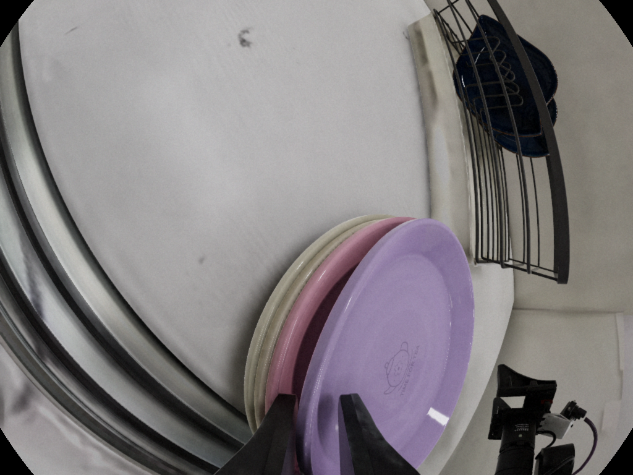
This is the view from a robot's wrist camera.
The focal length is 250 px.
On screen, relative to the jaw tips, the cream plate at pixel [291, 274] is higher.
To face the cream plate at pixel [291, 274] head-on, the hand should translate 0.5 inches left and 2.6 inches up.
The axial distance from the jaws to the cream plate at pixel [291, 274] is 0.8 inches.
